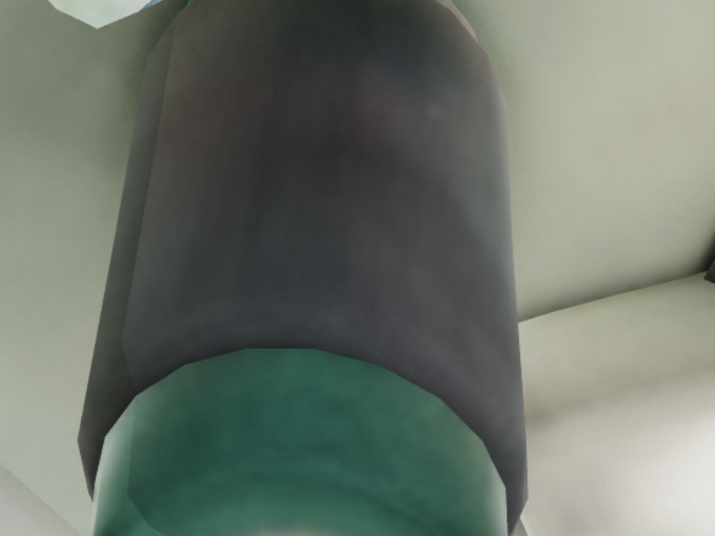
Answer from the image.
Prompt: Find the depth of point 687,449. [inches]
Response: approx. 8.9 inches

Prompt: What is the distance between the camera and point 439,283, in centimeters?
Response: approx. 15.0 centimeters

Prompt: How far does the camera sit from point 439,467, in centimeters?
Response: approx. 13.1 centimeters

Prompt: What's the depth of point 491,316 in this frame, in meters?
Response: approx. 0.156 meters

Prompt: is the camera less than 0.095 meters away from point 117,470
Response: no

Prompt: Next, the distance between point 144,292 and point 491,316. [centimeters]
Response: approx. 3.6 centimeters

